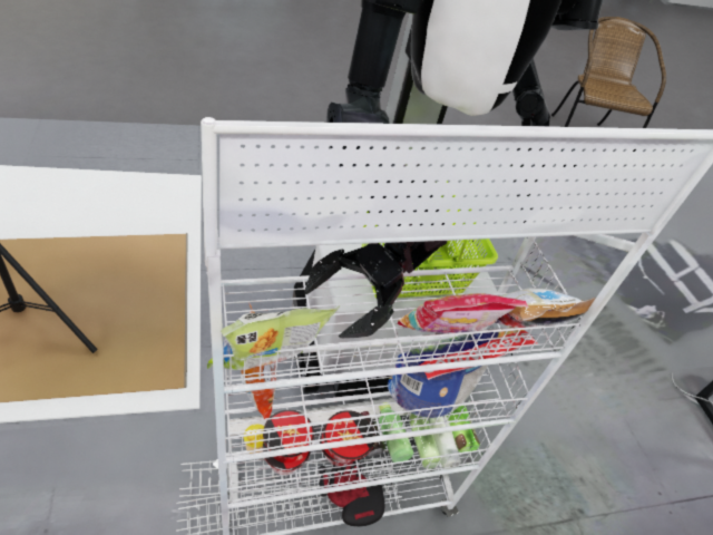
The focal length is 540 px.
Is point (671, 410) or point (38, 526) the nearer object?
point (38, 526)

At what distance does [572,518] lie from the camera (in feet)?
5.97

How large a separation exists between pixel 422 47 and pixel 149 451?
146.0 cm

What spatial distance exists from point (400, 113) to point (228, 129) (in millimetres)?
1015

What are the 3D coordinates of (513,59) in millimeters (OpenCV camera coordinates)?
(340, -451, 1175)

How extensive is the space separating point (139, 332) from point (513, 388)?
1454mm

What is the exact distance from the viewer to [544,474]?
1.92 metres

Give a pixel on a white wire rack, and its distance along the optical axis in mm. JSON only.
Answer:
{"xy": [549, 138], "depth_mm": 679}

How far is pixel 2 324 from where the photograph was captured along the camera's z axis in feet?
6.49

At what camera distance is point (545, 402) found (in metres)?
2.13

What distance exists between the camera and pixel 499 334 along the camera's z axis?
115.8 cm

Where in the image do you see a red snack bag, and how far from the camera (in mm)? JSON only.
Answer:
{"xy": [477, 304], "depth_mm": 913}

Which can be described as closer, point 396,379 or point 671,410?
point 396,379

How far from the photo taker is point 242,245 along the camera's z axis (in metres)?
0.70

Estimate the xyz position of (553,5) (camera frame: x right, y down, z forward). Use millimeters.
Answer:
(405, -541, 1116)

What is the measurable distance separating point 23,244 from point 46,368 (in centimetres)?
64.5

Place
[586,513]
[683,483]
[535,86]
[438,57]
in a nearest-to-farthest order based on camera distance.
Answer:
[438,57] < [535,86] < [586,513] < [683,483]

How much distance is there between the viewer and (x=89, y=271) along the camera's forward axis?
2210mm

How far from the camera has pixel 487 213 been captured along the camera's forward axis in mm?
757
